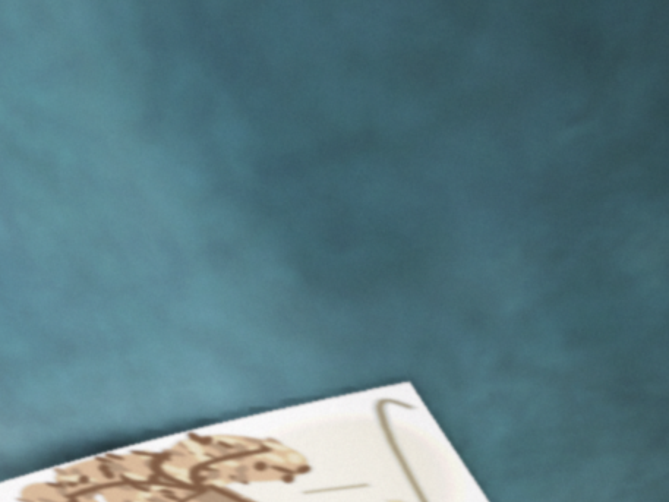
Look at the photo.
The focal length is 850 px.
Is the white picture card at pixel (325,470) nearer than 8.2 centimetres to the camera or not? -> No.
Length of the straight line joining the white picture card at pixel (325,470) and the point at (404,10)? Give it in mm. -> It comes to 100 millimetres.
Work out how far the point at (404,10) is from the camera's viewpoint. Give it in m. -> Looks like 0.117 metres.
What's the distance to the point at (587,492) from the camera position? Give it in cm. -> About 16.3 centimetres from the camera.
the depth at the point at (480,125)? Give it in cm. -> It's 12.4 centimetres away.
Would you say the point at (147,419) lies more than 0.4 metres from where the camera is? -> No.
